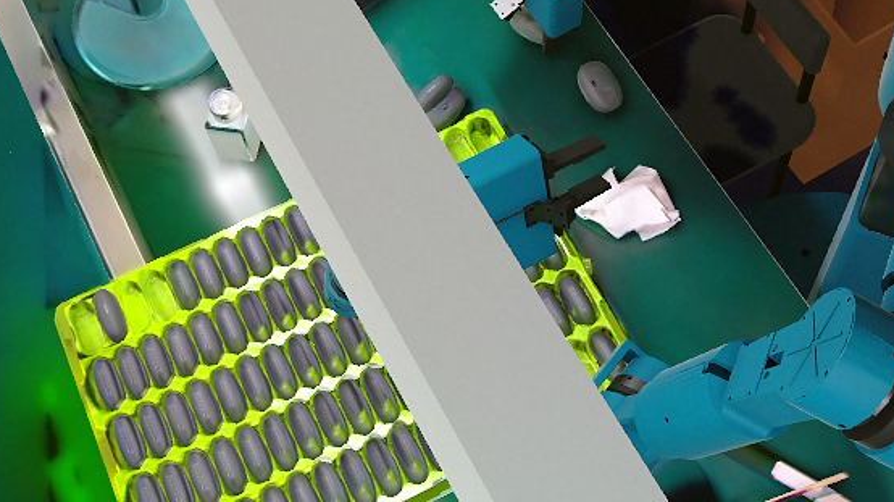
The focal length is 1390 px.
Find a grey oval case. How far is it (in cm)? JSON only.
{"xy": [363, 426], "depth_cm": 153.8}
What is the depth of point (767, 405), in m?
1.067
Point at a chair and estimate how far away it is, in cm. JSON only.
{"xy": [715, 115], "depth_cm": 204.6}
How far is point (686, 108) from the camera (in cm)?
205.7
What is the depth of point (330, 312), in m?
1.614
